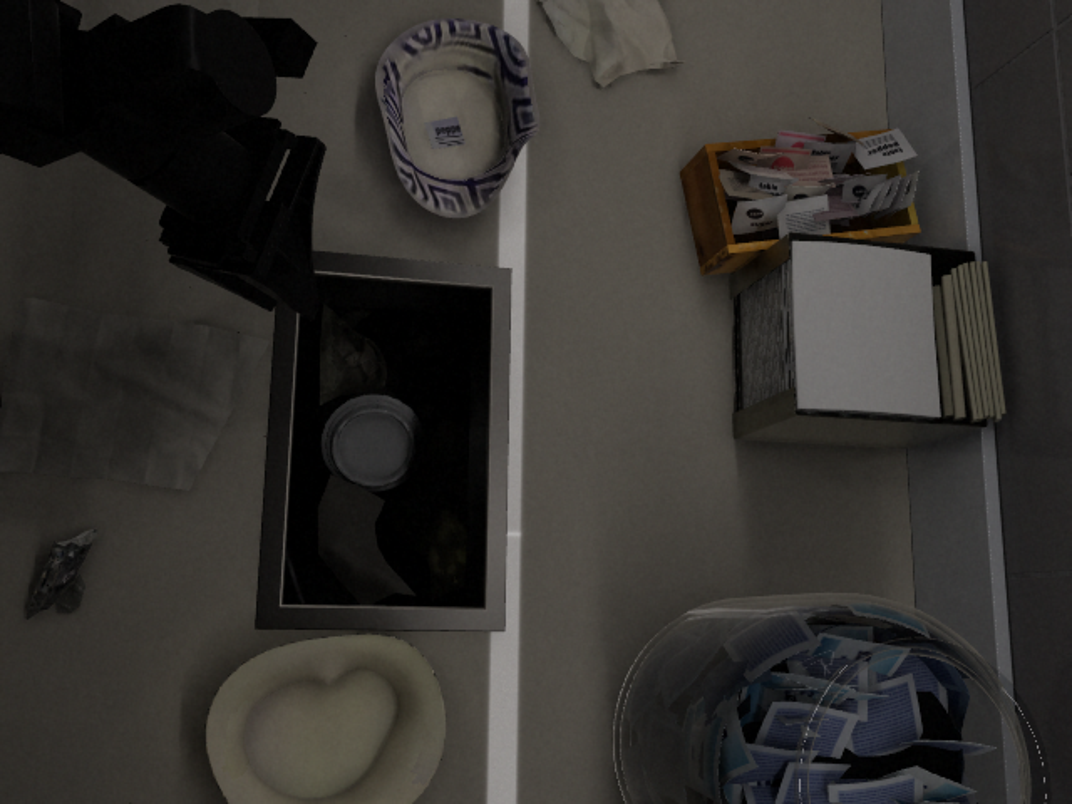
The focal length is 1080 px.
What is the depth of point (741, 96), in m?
0.963
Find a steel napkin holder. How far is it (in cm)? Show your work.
Location: (923, 312)
Edge pixels: (735, 340), (996, 340)
Apparent span = 996 − 735 = 261 px
Physical span ≈ 20.0 cm
Depth = focal length × physical span / apparent span = 1080 × 20.0 / 261 = 82.8 cm
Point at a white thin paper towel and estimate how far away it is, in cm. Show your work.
Location: (148, 426)
Edge pixels: (117, 480), (142, 318)
Apparent span = √((142 − 117)² + (480 − 318)²) = 164 px
Physical span ≈ 12.1 cm
Depth = focal length × physical span / apparent span = 1080 × 12.1 / 164 = 79.7 cm
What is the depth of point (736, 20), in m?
0.978
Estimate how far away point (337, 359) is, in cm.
101.6
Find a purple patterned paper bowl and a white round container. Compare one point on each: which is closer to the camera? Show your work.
Purple patterned paper bowl: at (441, 181), depth ≈ 86.7 cm
White round container: at (392, 432), depth ≈ 100.2 cm
Compare the depths: 86.7 < 100.2
Closer: purple patterned paper bowl
